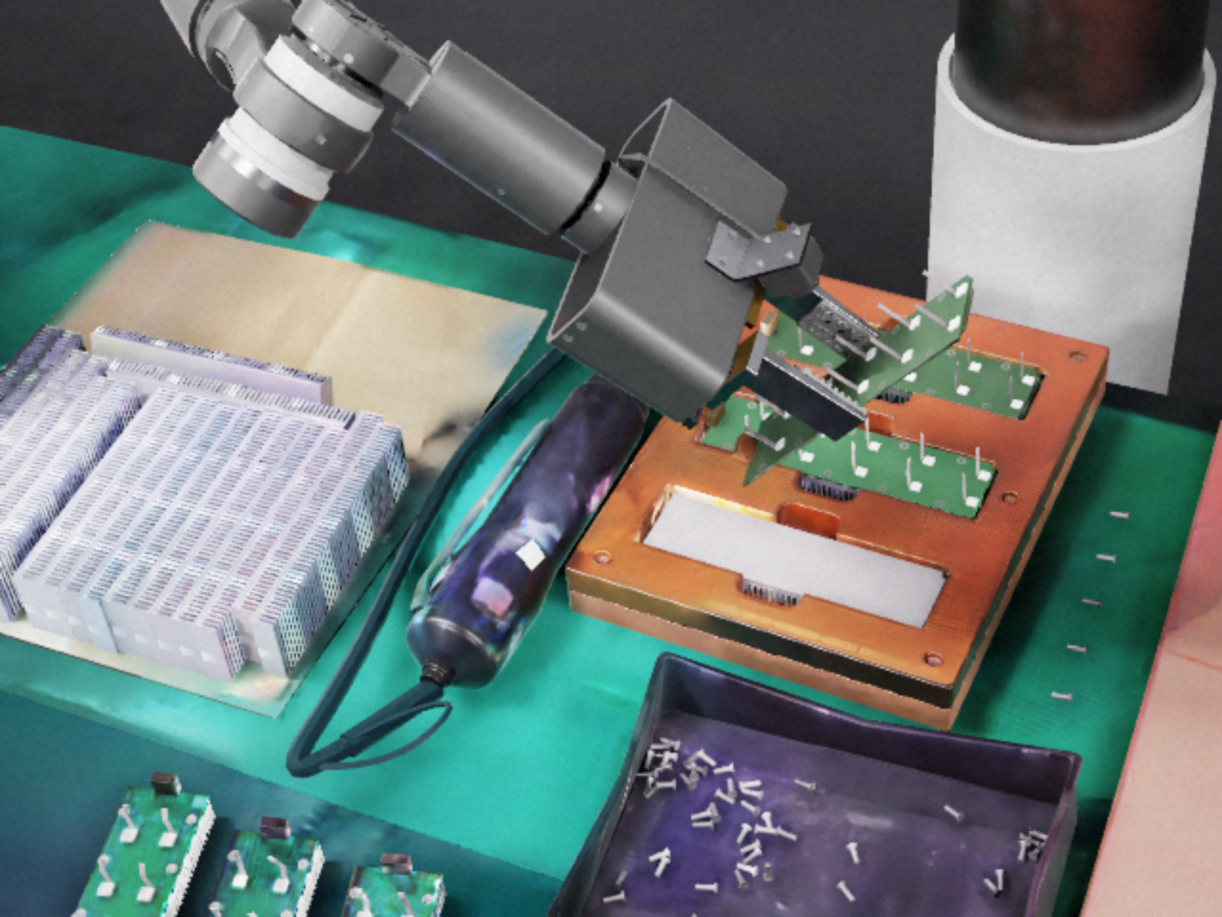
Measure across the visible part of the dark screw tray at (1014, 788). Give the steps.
Physical size ≈ 22.7 cm
Edges: (613, 785), (1057, 895)
Size in the image = √((1057 − 613)² + (895 − 785)²) = 457 px
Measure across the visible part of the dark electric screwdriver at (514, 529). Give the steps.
Physical size ≈ 5.9 cm
Edges: (474, 504), (563, 561)
Size in the image = √((563 − 474)² + (561 − 504)²) = 106 px
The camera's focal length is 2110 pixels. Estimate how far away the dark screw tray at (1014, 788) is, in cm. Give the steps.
Depth = focal length × physical size / size in the image = 2110 × 22.7 / 457 = 104.8 cm
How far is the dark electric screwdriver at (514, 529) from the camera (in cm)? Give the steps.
Depth = focal length × physical size / size in the image = 2110 × 5.9 / 106 = 117.4 cm
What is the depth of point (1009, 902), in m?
1.033
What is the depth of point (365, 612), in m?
1.203
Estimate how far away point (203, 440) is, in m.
1.245
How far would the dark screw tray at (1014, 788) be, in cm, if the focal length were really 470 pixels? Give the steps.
Depth = focal length × physical size / size in the image = 470 × 22.7 / 457 = 23.3 cm
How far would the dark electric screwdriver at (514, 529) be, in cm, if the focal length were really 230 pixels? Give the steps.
Depth = focal length × physical size / size in the image = 230 × 5.9 / 106 = 12.8 cm
